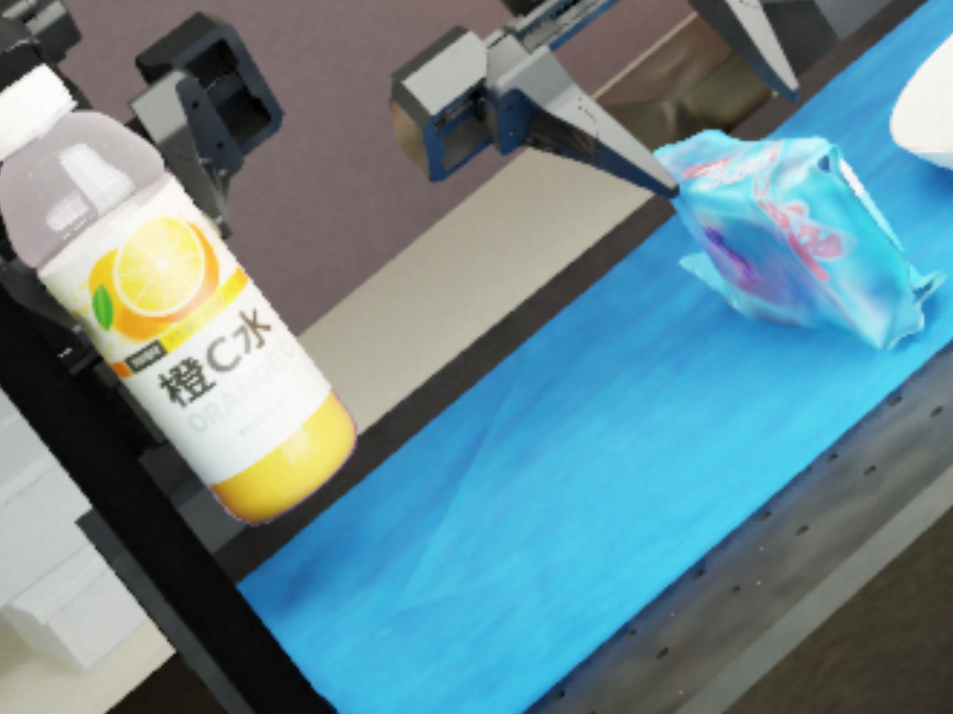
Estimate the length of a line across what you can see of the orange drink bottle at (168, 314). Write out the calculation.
Actual span ≈ 6.4 cm
Endpoints: (106, 361), (238, 262)
Span in pixels = √((238 - 106)² + (361 - 262)²) = 165 px
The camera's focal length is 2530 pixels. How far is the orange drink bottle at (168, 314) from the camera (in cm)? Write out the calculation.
Distance from the camera = focal length · actual span / span in pixels = 2530 · 6.4 / 165 = 98.1 cm
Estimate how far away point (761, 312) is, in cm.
98.4
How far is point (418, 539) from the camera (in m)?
1.030
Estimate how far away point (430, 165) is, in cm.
97.7
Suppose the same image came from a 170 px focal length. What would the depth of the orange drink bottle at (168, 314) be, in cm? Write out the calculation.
Distance from the camera = focal length · actual span / span in pixels = 170 · 6.4 / 165 = 6.6 cm
